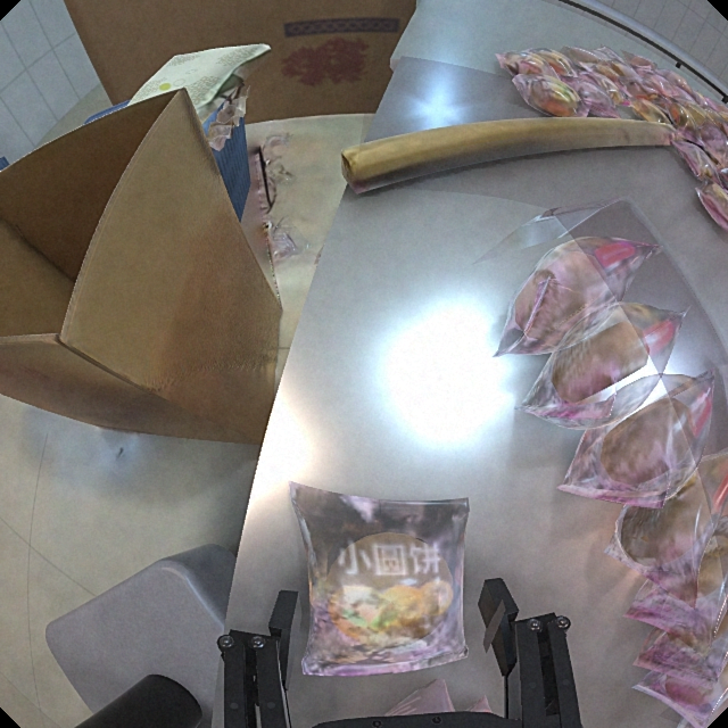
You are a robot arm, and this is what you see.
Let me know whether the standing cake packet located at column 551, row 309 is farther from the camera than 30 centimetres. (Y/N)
N
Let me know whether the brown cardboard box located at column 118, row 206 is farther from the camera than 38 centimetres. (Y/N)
N
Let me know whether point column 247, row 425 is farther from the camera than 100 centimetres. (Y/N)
N
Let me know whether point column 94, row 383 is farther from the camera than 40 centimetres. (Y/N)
N
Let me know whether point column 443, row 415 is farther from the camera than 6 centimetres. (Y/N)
Y
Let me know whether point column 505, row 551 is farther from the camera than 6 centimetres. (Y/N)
Y
